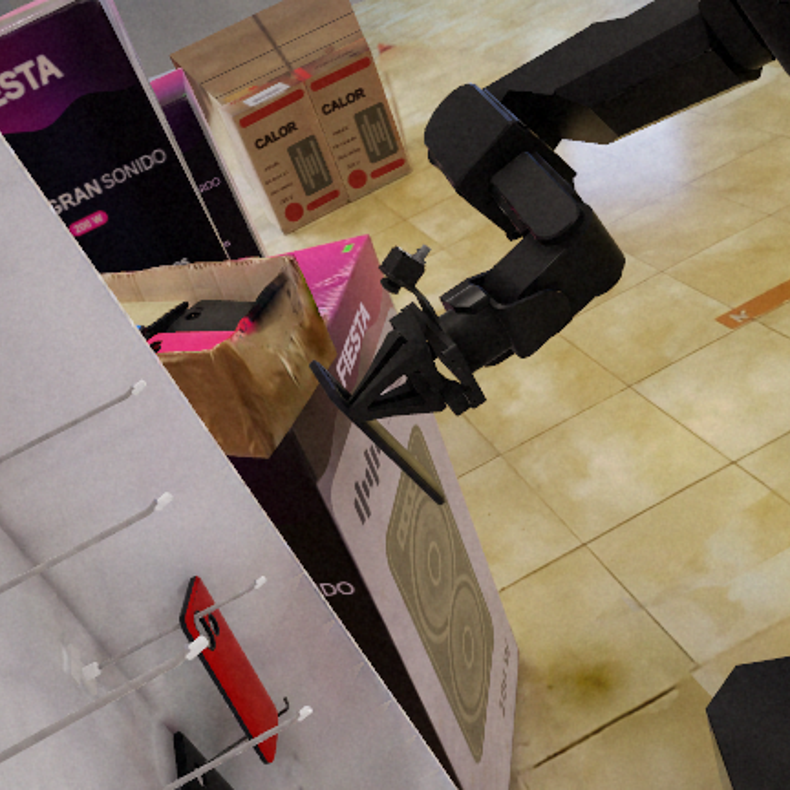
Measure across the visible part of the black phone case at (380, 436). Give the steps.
True size: about 18.6 cm
Endpoints: (309, 365), (446, 502)
Apparent size = sqrt((446 - 309)^2 + (502 - 365)^2) = 194 px
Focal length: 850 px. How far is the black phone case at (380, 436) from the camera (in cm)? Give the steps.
Depth = focal length * true size / apparent size = 850 * 18.6 / 194 = 81.5 cm
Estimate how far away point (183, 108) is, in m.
2.302
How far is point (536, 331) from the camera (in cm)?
70.3
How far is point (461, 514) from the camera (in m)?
1.455
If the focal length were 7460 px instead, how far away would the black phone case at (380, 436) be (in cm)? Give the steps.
Depth = focal length * true size / apparent size = 7460 * 18.6 / 194 = 715.2 cm
